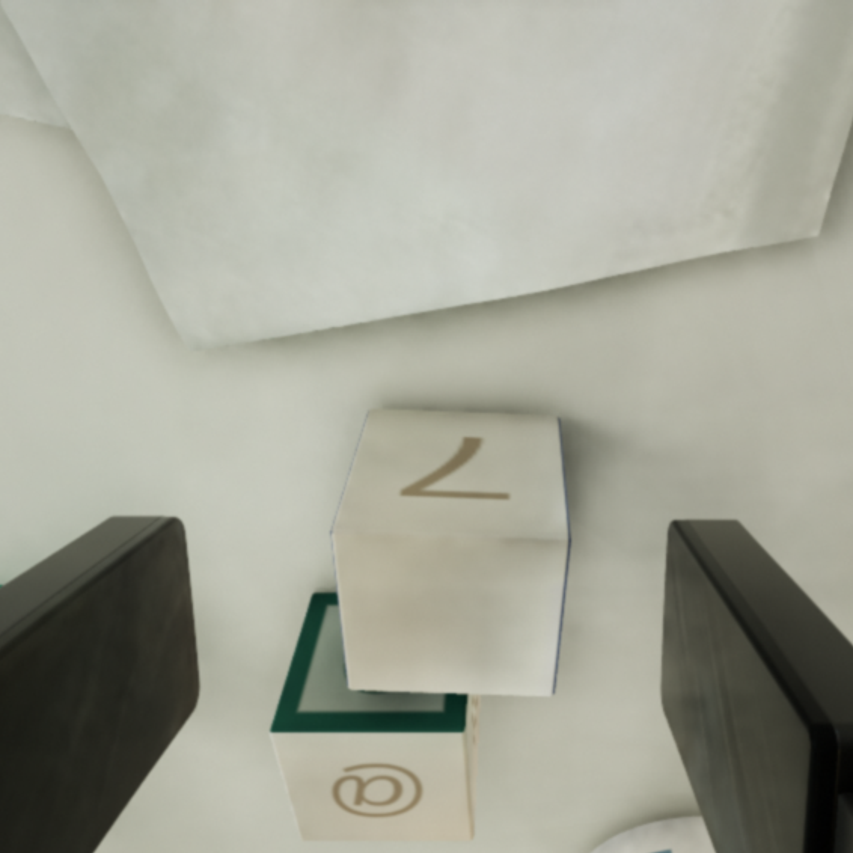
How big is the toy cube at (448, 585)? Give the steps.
Physical size ≈ 4.1 cm
Endpoints: (444, 692), (455, 411)
Size in the image = √((455 - 444)² + (692 - 411)²) = 281 px
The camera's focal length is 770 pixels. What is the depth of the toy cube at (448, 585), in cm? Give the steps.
Depth = focal length · physical size / size in the image = 770 · 4.1 / 281 = 11.2 cm
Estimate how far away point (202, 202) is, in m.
0.101
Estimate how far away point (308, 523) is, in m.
0.134
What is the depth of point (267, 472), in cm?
12.8
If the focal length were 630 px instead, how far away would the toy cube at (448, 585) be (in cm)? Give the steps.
Depth = focal length · physical size / size in the image = 630 · 4.1 / 281 = 9.2 cm
